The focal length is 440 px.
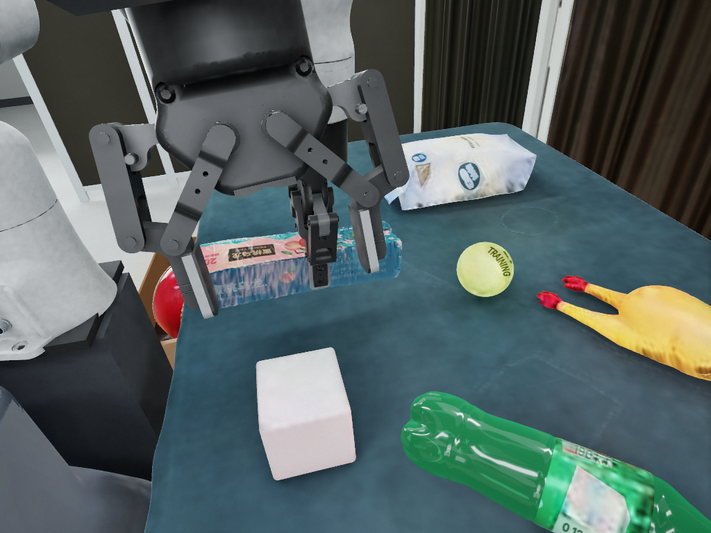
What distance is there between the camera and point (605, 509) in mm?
282

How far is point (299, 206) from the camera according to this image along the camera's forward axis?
0.411 metres

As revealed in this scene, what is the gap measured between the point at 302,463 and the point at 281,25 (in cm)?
31.8

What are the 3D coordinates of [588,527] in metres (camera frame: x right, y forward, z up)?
(0.151, 0.285, -0.169)

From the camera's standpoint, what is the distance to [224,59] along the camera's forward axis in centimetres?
17.2

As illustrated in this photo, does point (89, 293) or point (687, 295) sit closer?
point (687, 295)

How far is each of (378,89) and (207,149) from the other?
86 mm

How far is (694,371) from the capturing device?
40.4cm

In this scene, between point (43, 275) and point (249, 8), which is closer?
point (249, 8)

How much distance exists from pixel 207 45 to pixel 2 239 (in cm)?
43.0

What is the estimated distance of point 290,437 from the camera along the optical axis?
1.117ft

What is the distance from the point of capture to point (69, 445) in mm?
626

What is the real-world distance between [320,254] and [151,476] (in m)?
0.535

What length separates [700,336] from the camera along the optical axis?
39.5 cm

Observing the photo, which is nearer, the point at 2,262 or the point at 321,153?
the point at 321,153

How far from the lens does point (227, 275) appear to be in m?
0.427

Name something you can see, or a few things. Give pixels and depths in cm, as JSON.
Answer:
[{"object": "yellow tennis ball", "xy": [483, 271], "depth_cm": 50.4}, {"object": "pale pink cube block", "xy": [319, 427], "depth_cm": 34.2}, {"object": "yellow rubber chicken", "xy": [667, 334], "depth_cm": 41.2}, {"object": "green plastic bottle", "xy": [591, 498], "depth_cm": 28.6}, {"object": "white tissue pack", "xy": [477, 173], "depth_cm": 71.8}]

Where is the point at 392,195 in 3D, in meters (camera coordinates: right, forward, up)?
(0.062, 0.730, 0.118)
